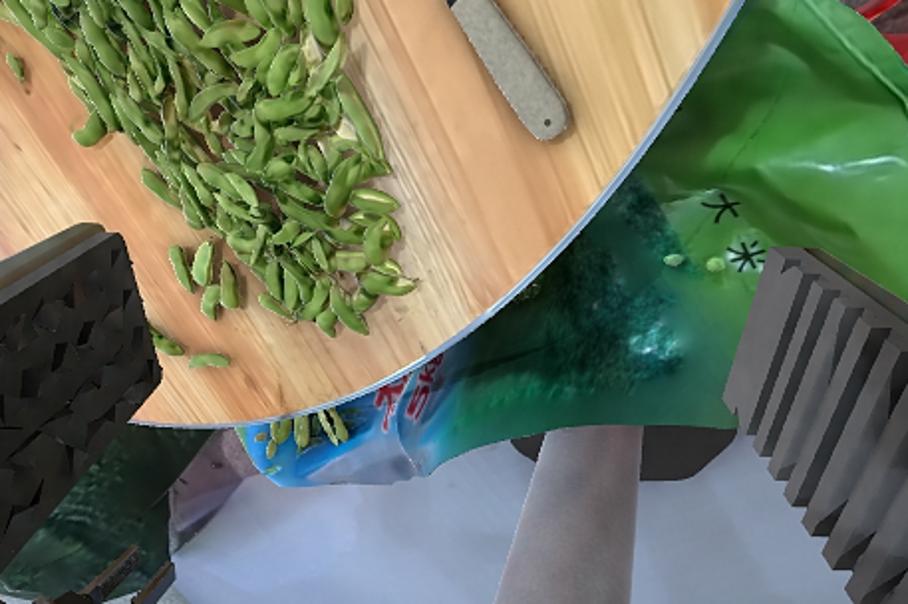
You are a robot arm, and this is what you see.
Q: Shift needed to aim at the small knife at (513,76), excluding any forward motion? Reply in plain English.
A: The move is 0.023 metres right and 0.007 metres up.
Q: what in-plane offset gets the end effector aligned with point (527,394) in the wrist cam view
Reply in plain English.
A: Translate 0.048 metres right and 0.266 metres down.
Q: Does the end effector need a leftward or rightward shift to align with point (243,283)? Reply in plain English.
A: It's left for point (243,283).
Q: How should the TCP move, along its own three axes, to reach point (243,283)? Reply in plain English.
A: The fingertips will meet point (243,283) after a gripper-frame move of 0.172 metres left, 0.145 metres down and 0.308 metres forward.
